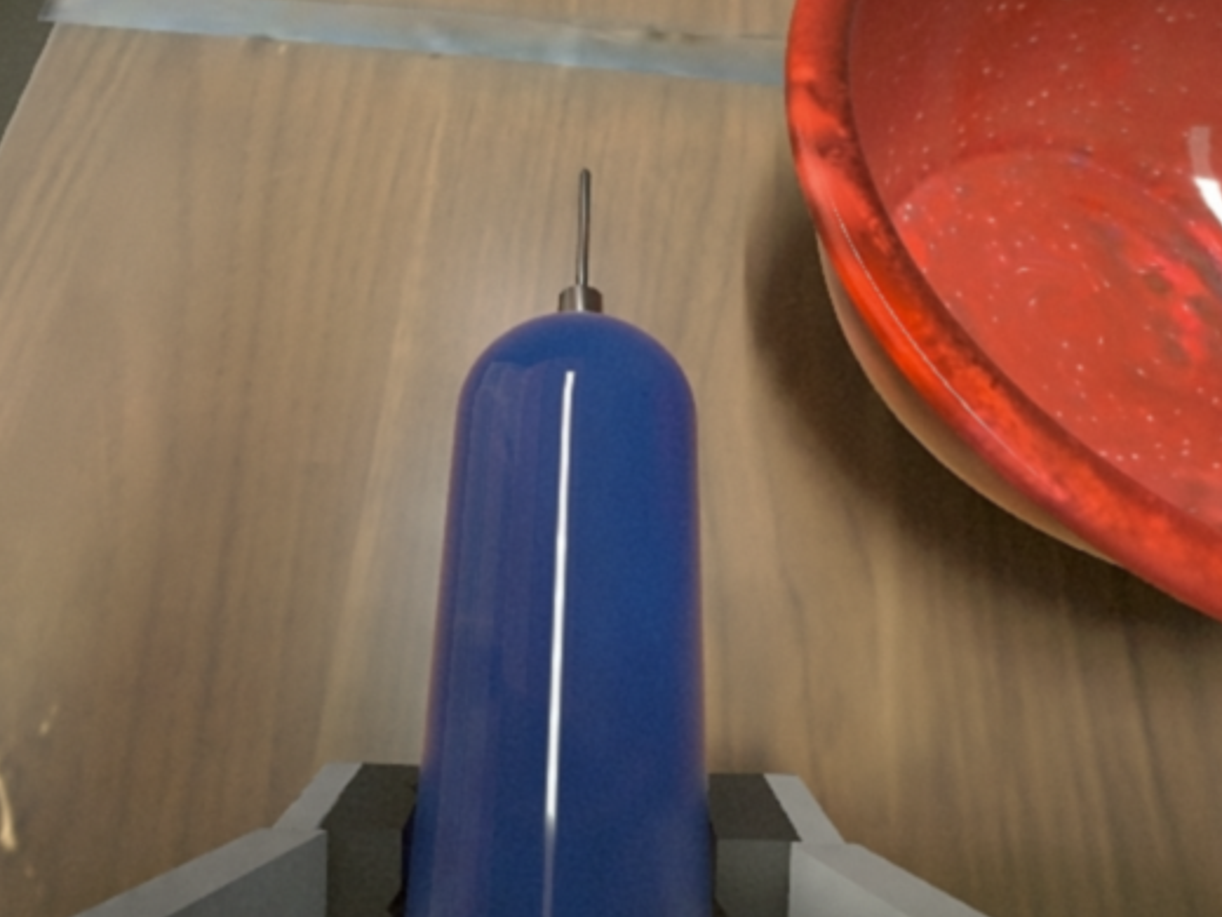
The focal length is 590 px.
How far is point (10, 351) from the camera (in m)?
0.132
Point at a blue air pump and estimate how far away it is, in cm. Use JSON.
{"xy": [527, 810], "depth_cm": 5.8}
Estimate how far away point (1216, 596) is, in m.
0.065
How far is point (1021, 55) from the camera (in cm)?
13.9
